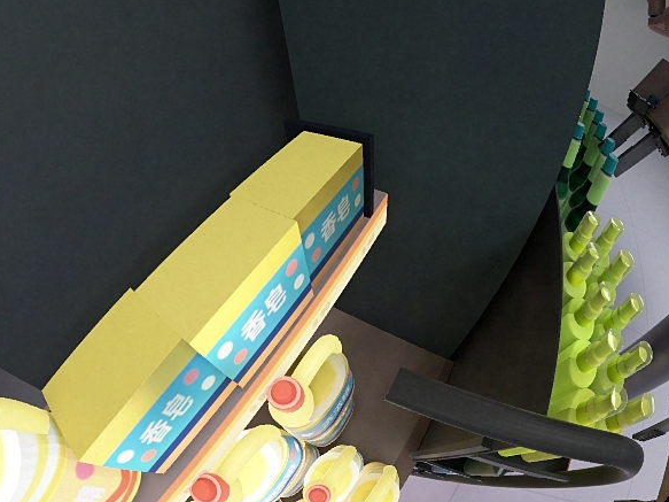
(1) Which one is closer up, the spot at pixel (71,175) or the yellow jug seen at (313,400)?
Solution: the spot at pixel (71,175)
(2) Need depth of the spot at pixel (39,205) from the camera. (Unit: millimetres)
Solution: about 204 millimetres
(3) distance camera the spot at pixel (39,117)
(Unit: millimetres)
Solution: about 172 millimetres
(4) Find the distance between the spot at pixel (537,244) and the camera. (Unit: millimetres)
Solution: about 361 millimetres
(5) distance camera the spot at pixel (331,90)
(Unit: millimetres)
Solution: about 359 millimetres
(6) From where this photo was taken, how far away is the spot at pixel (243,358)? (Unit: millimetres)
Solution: about 259 millimetres
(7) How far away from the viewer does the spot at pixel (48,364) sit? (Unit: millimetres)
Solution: about 249 millimetres
